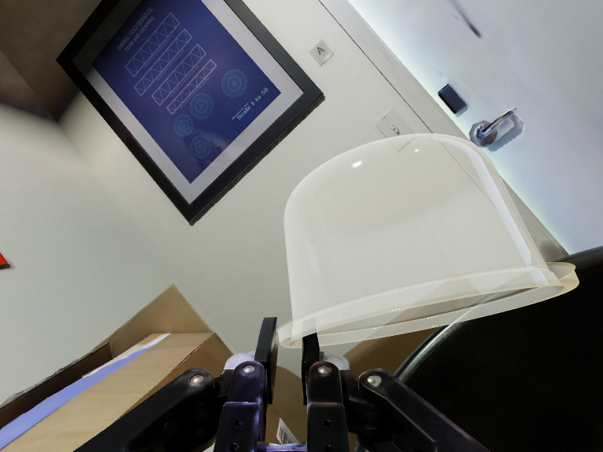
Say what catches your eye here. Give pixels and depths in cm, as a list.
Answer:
- plastic bowl (403, 223): 13.9 cm

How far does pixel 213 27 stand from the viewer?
121.1 centimetres

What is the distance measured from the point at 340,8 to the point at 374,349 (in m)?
1.037

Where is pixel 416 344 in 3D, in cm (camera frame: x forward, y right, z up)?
(105.1, 33.1, -34.0)

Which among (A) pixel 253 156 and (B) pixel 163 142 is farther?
(B) pixel 163 142

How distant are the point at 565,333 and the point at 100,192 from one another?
141.0 cm

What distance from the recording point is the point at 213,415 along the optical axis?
0.137 m

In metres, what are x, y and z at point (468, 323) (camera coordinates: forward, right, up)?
(0.307, 0.140, -0.082)

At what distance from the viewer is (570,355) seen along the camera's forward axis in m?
0.286

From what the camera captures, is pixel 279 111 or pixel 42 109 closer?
pixel 279 111

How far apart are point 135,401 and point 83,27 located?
1.429 metres

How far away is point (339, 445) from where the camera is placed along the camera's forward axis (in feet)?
0.338

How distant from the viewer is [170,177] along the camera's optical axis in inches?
51.36

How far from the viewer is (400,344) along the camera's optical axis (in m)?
1.062

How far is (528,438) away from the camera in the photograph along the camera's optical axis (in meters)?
0.298

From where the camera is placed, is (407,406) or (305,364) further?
(305,364)

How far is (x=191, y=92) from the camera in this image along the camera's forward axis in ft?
4.108

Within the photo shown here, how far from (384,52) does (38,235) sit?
111.2 cm
